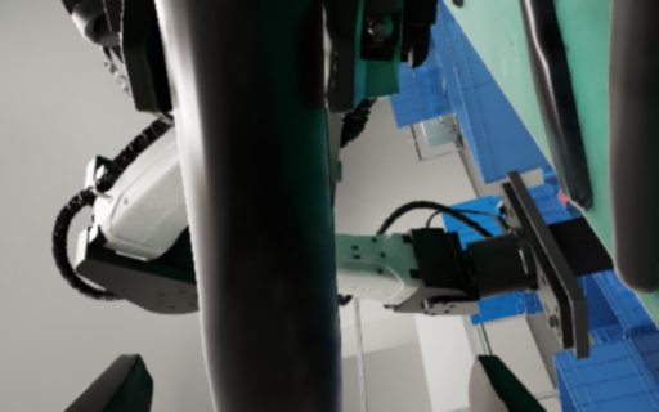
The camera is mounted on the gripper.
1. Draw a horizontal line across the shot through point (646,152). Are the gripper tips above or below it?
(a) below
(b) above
a
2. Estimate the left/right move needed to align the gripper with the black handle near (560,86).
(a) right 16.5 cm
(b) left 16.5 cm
a
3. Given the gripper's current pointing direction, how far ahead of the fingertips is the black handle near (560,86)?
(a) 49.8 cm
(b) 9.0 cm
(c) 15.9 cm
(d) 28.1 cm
d
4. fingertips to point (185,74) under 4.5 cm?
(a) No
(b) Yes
a
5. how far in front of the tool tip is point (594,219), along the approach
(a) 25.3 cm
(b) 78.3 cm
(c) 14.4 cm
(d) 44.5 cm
a
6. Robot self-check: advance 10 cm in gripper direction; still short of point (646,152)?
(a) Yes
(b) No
a
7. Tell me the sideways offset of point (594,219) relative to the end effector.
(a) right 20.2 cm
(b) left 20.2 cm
a
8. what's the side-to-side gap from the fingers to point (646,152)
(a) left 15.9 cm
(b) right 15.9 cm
b
